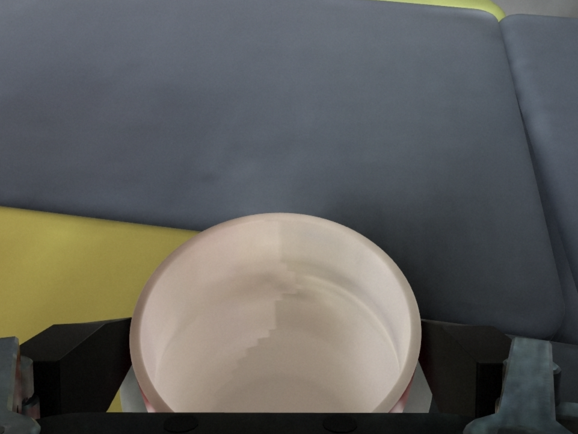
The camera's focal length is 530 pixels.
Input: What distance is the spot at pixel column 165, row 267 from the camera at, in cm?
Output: 15.4
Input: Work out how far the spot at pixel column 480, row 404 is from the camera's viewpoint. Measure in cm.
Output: 9.7
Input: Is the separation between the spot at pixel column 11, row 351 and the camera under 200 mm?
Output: Yes.
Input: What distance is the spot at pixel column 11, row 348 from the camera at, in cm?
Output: 7.6
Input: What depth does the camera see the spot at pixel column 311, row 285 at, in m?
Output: 0.194
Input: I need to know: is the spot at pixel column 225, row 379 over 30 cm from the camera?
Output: No.
